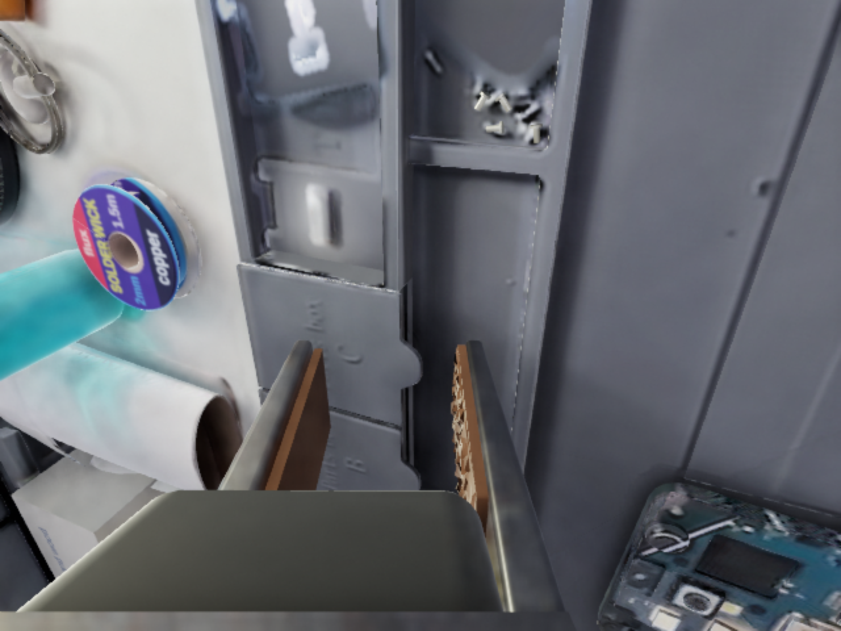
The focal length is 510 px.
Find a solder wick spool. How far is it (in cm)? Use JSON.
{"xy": [124, 255], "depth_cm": 16.7}
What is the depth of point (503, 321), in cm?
13.1
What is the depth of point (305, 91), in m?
0.12
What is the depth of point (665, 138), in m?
0.10
